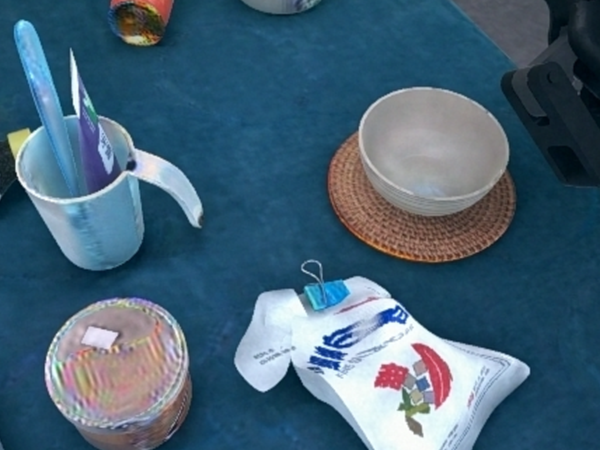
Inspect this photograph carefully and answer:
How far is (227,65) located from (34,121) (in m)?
0.188

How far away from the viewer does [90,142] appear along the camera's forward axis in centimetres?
43.4

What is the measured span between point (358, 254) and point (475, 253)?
9.4 centimetres

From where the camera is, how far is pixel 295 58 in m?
0.672

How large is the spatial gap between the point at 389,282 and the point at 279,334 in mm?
115

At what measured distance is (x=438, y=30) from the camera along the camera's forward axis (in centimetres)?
70.5

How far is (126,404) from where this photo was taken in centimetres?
40.1

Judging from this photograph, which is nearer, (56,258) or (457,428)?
(457,428)

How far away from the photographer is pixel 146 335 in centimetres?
42.7

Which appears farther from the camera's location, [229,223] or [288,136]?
[288,136]

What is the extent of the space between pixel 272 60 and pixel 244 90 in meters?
0.049

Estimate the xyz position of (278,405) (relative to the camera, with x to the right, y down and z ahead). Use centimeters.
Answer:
(-1.5, 12.5, 47.1)

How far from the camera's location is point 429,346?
44.3 centimetres

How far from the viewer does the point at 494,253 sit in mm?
550

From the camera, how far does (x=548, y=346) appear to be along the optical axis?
1.658ft

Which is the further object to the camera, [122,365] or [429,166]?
[429,166]

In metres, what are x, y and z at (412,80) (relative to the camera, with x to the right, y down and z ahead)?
(0.110, -0.140, 0.661)
